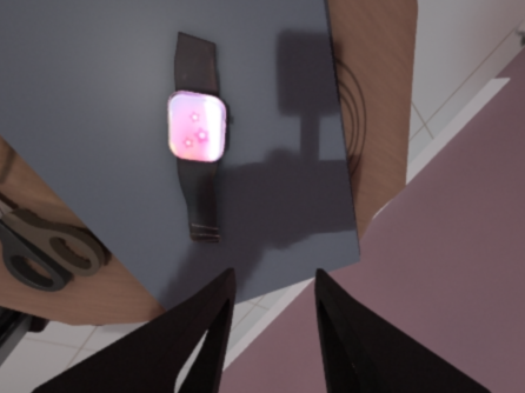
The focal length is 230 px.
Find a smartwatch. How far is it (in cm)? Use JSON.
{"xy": [205, 137], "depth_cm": 15.7}
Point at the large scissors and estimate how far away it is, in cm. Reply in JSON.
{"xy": [26, 239], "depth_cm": 20.0}
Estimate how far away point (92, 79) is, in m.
0.142
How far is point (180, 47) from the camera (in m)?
0.137
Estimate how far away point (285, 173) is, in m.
0.195
